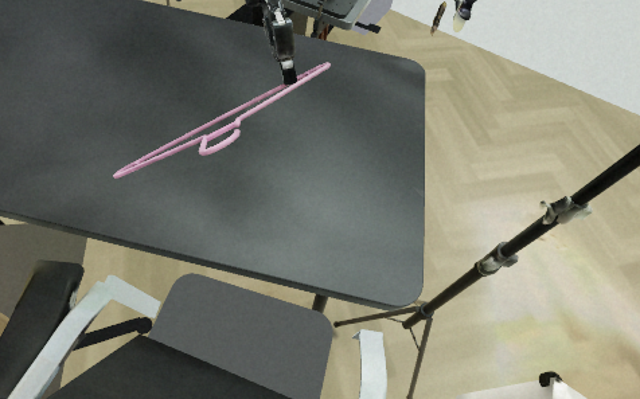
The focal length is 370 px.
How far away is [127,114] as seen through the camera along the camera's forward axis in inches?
31.61

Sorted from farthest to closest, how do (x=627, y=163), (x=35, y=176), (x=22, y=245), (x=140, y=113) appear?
(x=22, y=245) > (x=140, y=113) > (x=35, y=176) > (x=627, y=163)

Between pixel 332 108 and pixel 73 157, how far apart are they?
58.2 cm

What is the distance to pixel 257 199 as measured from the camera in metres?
0.747

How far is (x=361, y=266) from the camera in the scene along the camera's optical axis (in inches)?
27.96

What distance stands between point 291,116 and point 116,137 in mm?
389

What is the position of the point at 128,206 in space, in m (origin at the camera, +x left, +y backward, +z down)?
(0.369, -0.697, 0.010)

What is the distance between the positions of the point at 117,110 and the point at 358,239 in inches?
23.81

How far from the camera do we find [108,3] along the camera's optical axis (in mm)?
988

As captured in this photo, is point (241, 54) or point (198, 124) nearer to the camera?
point (198, 124)

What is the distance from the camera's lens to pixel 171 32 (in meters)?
0.962

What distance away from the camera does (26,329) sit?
662mm

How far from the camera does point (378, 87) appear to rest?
3.172 feet

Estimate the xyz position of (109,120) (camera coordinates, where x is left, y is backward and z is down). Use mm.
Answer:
(469, -789, -179)

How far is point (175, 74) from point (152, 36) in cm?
16.5

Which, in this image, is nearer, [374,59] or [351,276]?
[351,276]

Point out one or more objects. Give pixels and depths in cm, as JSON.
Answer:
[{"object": "pink coat hanger", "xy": [211, 151], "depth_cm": 41.3}]

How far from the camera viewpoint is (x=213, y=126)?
822 millimetres
